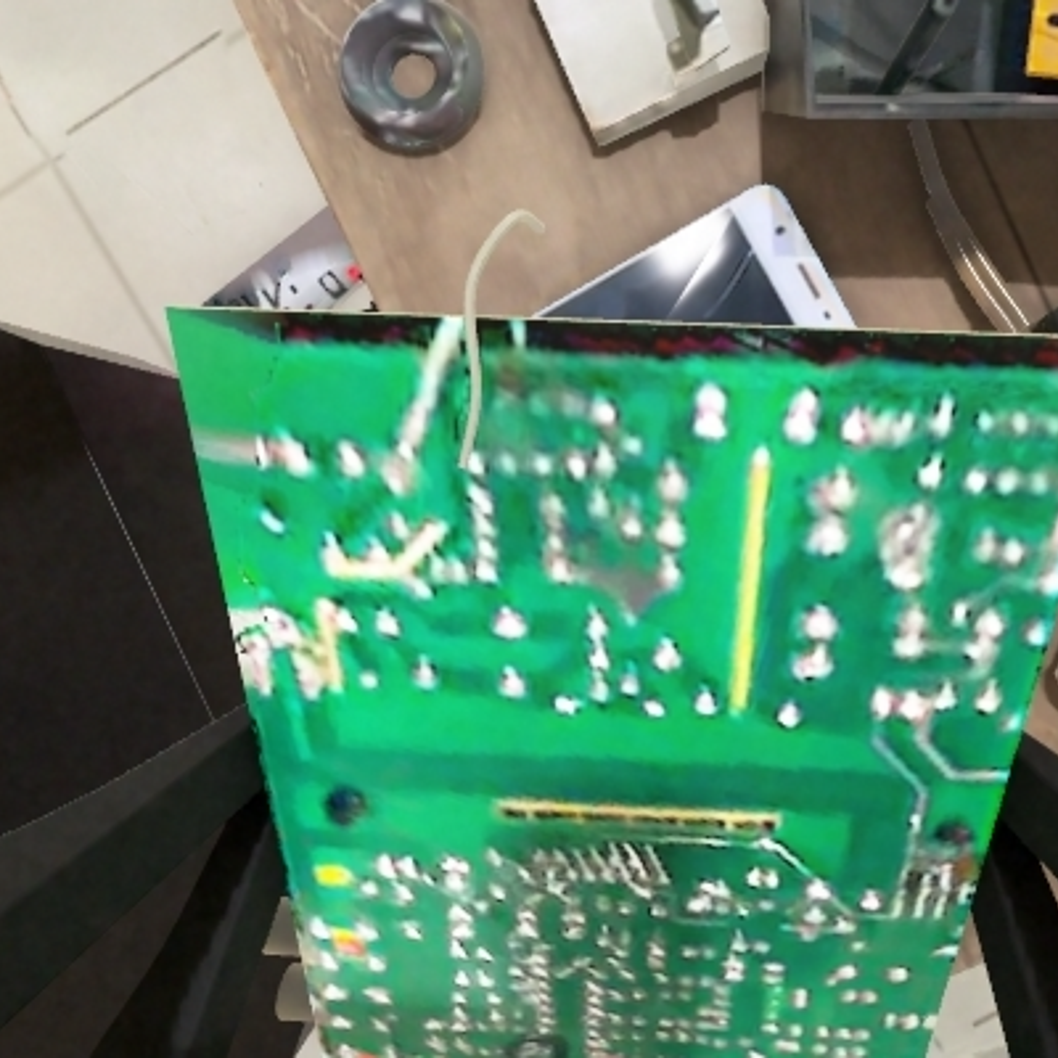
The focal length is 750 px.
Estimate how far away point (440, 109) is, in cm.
23.8
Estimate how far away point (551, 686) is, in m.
0.089
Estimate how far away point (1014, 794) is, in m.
0.090
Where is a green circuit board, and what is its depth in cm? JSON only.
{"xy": [527, 673], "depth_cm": 8.8}
